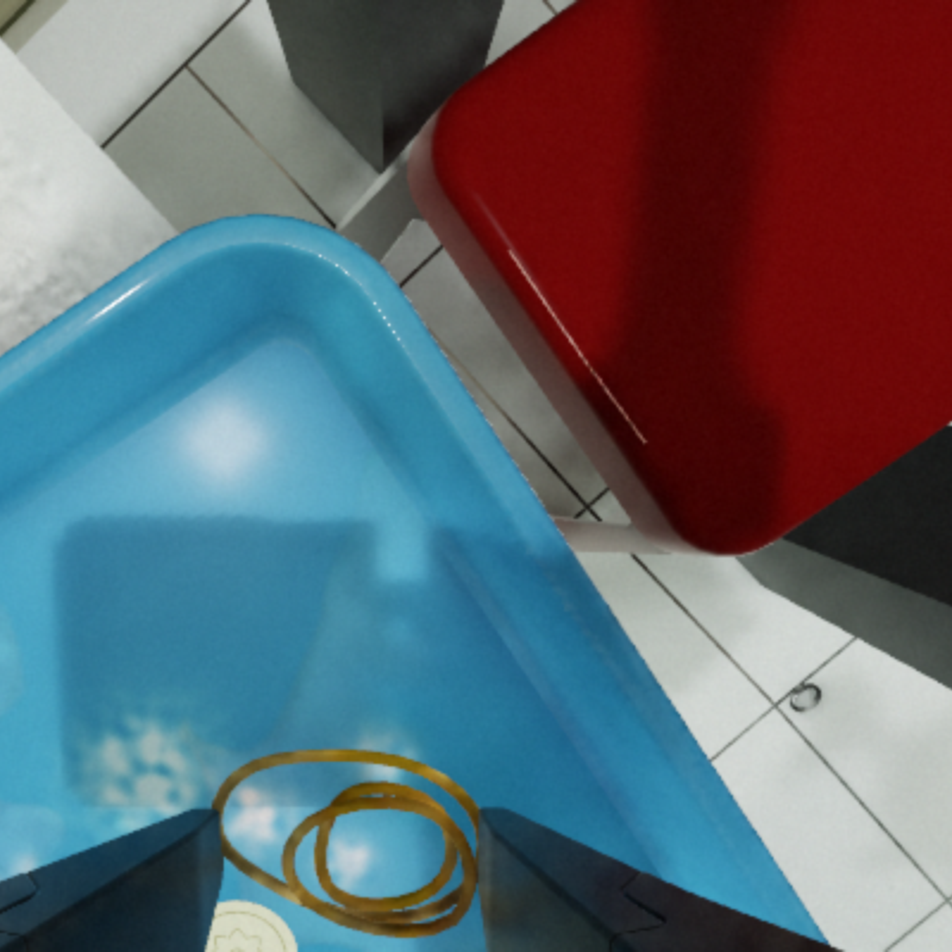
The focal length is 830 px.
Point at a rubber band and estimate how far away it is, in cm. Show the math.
Pixel: (362, 907)
Edge pixels: (345, 750), (345, 927)
Span in pixels = 927 - 750 = 177 px
Actual span ≈ 2.4 cm
Distance = focal length × actual span / span in pixels = 830 × 2.4 / 177 = 11.3 cm
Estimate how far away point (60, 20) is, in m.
0.875
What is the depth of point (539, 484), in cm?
93.1
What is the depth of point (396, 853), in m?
0.184
